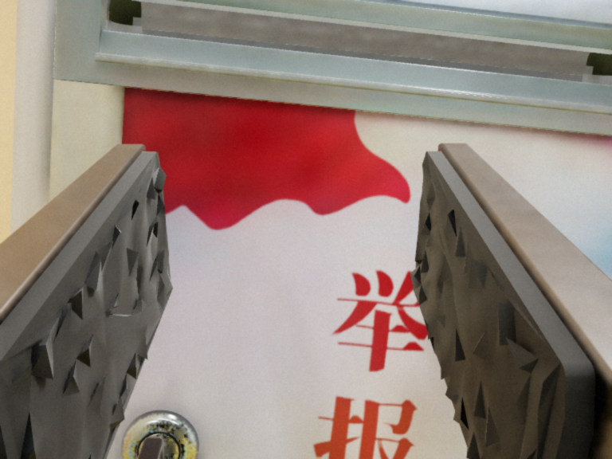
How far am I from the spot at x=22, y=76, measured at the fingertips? around 0.116 metres
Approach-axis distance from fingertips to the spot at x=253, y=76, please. around 0.080 metres
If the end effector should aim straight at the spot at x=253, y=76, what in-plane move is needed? 0.011 metres to the left, 0.007 metres up
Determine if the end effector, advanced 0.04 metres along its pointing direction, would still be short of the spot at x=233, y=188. yes
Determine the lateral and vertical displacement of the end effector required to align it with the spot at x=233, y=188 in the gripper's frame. 0.017 metres to the left, 0.022 metres down
